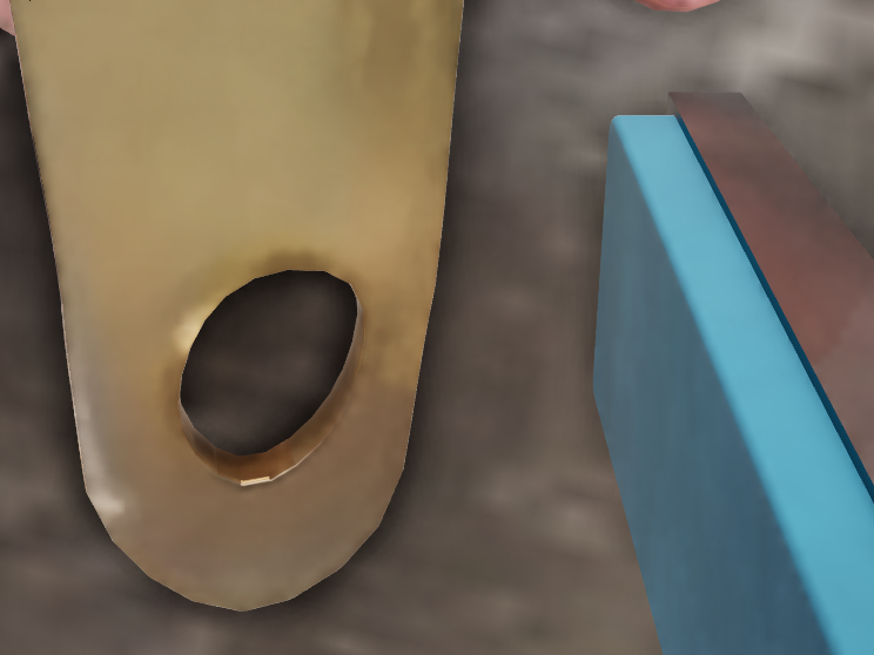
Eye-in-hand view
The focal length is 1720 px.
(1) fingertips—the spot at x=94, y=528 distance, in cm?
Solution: 3.5
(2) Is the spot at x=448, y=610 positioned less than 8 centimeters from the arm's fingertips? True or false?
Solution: true
